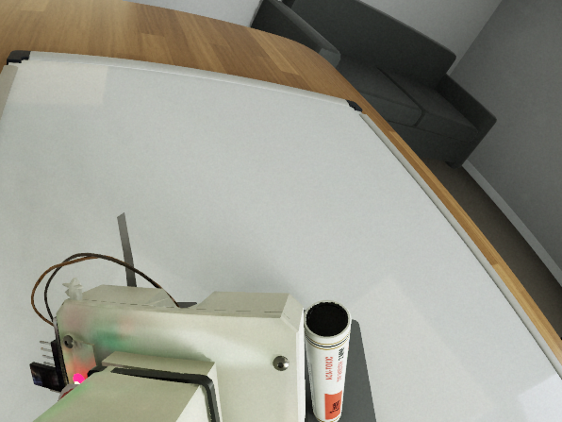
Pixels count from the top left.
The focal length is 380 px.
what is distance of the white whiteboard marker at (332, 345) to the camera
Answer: 126 millimetres
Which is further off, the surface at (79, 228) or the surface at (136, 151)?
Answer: the surface at (136, 151)
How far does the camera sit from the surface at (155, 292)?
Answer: 112 millimetres
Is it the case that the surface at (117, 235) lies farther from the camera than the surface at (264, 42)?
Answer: no
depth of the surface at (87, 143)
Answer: 319 millimetres
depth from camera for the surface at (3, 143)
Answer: 273 millimetres
